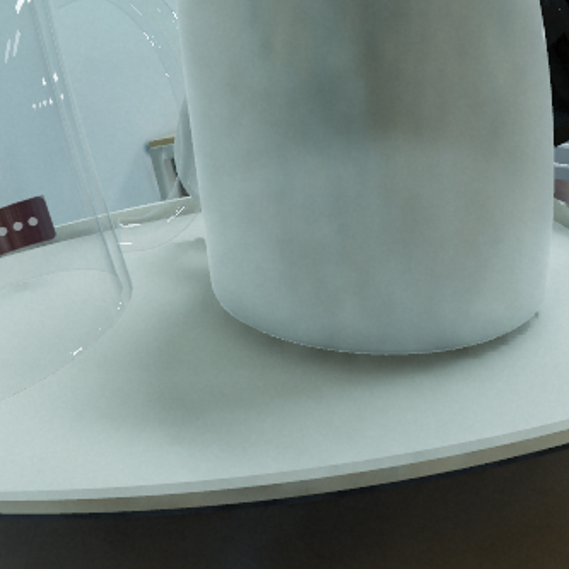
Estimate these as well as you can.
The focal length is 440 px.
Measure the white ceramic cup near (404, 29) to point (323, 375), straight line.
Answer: 53 mm
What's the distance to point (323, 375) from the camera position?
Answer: 70 mm
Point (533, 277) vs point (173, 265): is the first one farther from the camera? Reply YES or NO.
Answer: NO
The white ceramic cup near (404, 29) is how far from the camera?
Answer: 51 mm
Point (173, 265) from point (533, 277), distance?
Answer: 91 mm
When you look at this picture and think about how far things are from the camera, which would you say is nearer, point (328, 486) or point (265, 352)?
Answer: point (328, 486)
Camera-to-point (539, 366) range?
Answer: 66 mm
